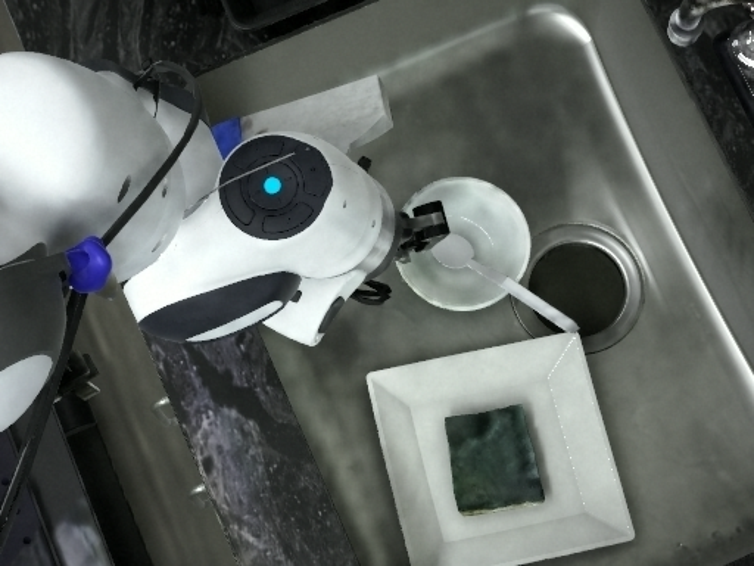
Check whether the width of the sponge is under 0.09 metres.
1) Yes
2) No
1) Yes
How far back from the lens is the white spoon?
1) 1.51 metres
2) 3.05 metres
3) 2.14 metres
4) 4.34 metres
1) 1.51 metres
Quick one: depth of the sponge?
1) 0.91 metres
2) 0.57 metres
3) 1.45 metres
3) 1.45 metres
